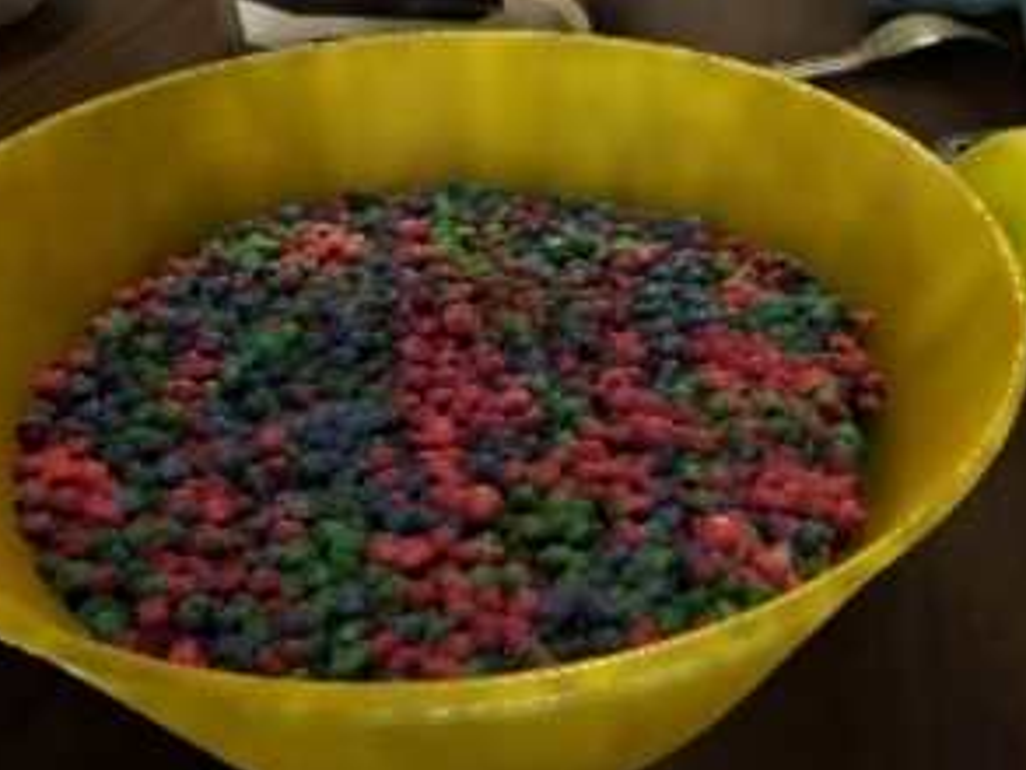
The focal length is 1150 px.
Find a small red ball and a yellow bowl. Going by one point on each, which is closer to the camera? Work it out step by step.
Small red ball: at (632, 495), depth ≈ 18.0 cm
Yellow bowl: at (702, 127), depth ≈ 24.9 cm
Compare the depths: 18.0 < 24.9
Closer to the camera: small red ball
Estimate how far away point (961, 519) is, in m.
0.226
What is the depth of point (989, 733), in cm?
18.6
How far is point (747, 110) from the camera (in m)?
0.243
